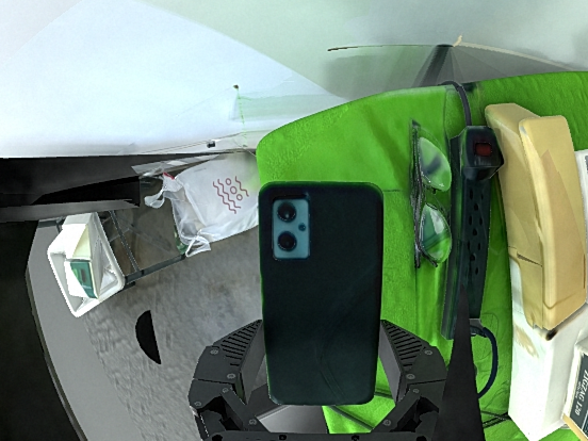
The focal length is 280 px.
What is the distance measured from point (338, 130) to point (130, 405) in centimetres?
179.8

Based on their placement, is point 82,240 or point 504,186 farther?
point 82,240

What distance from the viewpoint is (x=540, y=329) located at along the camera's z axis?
0.21m

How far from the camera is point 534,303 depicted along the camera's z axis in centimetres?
21.7

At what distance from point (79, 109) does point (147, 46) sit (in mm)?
218

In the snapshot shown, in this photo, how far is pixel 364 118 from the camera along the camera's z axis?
283 mm

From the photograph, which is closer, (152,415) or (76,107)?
(76,107)

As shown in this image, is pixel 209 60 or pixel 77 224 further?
pixel 77 224

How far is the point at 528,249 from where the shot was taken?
0.22 metres

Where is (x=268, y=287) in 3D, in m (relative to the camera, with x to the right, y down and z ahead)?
(-0.018, 0.046, 0.192)

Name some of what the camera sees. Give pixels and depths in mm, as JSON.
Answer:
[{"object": "black power strip", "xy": [474, 146], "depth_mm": 238}, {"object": "eyeglasses", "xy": [437, 227], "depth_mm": 266}, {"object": "white plastic bag", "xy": [195, 199], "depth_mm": 909}, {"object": "black smartphone", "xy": [342, 303], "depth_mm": 187}]

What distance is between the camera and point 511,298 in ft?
0.89

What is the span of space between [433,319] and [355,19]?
36.5cm

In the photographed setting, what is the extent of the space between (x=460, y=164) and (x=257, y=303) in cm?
97.4

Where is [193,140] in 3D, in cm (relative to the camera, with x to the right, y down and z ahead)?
(-28.1, -22.5, 74.1)

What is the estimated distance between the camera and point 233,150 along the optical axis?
919mm

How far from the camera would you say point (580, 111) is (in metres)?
0.24

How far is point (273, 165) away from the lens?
0.973 feet
